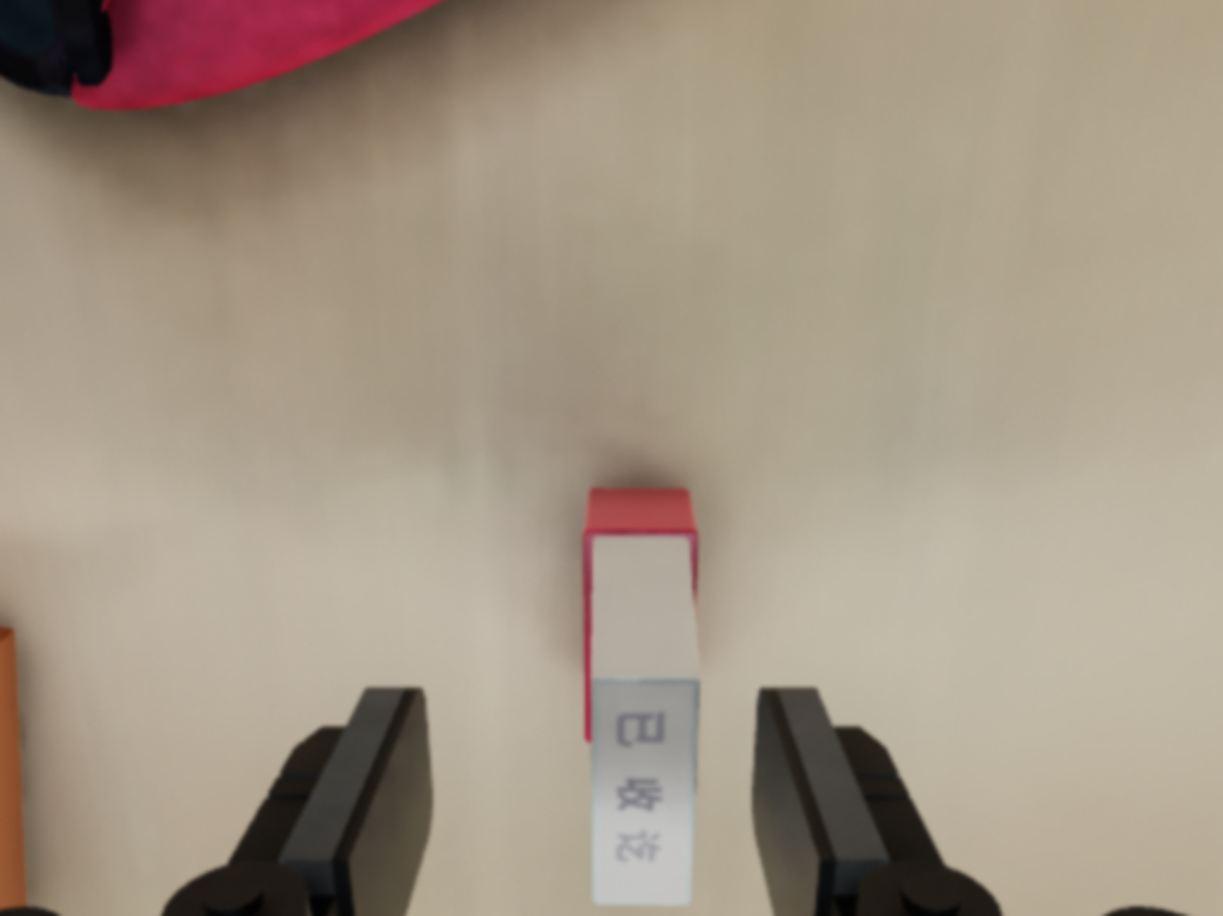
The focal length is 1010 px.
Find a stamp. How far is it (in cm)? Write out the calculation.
Location: (641, 855)
Edge pixels: (585, 697), (699, 697)
Apparent size = 699 - 585 = 114 px
Real size ~ 1.3 cm
Depth = focal length * real size / apparent size = 1010 * 1.3 / 114 = 11.5 cm
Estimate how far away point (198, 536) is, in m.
0.18
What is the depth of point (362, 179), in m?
0.16
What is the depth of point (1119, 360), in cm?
16.7
